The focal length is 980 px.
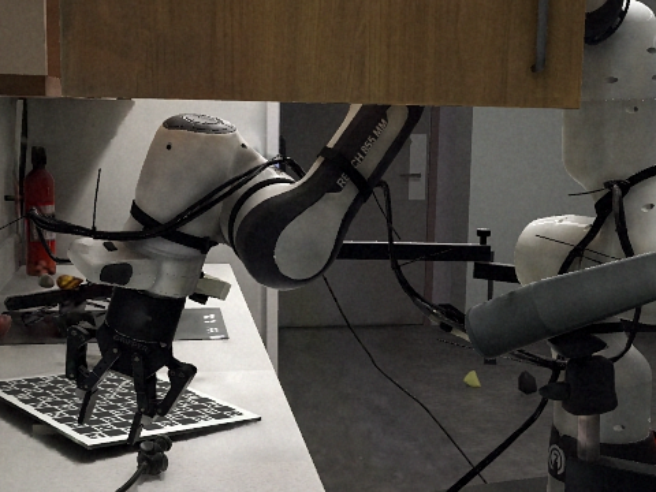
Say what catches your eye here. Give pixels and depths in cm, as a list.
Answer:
- black angular contraption [71,305]: 206.9 cm
- fire extinguisher [38,196]: 274.4 cm
- black gooseneck clamp [148,458]: 129.6 cm

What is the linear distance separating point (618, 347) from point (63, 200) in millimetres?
2172

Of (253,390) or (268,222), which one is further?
(253,390)

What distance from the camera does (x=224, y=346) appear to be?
6.614 ft

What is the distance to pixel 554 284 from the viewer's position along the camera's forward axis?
0.513m

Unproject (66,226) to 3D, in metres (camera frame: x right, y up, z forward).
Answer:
(-0.260, 0.020, 0.984)

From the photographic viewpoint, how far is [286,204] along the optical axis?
925mm

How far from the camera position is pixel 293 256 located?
0.928 m

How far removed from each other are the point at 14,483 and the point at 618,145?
865 millimetres

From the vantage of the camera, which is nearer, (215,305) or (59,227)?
(59,227)

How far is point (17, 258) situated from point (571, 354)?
8.420 feet

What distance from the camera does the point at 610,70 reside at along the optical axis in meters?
1.030

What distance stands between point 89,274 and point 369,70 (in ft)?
1.100

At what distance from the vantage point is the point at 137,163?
2.975 metres

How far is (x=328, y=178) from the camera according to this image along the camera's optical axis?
934mm

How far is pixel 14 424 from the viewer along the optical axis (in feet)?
4.971

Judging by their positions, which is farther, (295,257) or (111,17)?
(295,257)

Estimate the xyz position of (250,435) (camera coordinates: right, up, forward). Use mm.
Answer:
(-116, -285, 1477)
